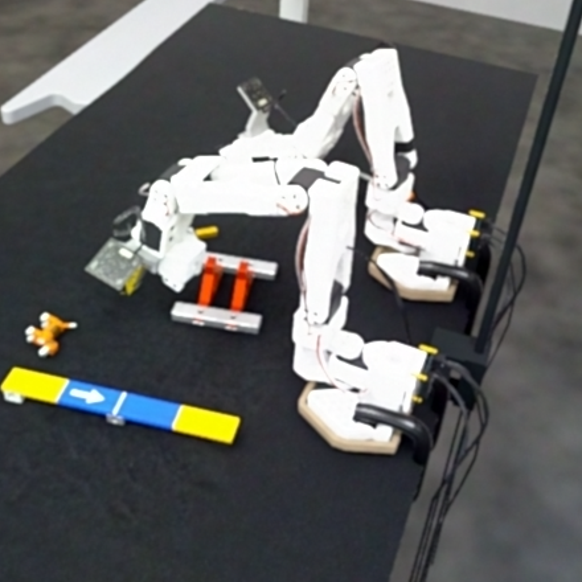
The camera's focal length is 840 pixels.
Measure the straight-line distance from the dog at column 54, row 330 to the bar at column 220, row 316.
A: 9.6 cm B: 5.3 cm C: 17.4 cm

C

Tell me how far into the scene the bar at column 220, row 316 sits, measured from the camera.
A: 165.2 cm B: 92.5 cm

B

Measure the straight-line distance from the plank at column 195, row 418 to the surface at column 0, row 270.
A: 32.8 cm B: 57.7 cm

A

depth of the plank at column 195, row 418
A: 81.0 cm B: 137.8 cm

A

